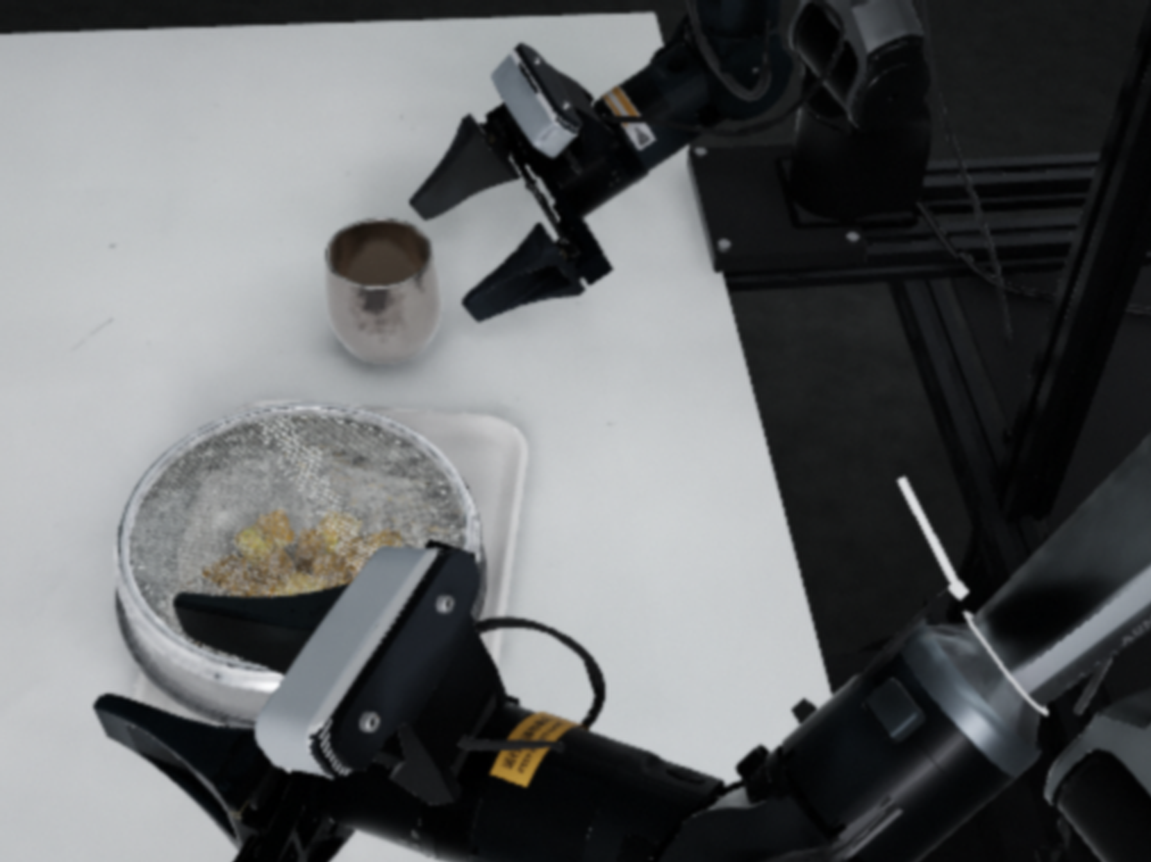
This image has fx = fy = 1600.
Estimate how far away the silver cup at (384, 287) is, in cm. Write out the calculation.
Real size ≈ 9.4 cm
Endpoints: (384, 218), (384, 363)
Size in pixels = 363 − 218 = 145 px
Distance = focal length × real size ÷ size in pixels = 1600 × 9.4 ÷ 145 = 103.7 cm
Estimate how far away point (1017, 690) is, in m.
0.491
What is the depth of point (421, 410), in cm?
102.2
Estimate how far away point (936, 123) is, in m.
2.529
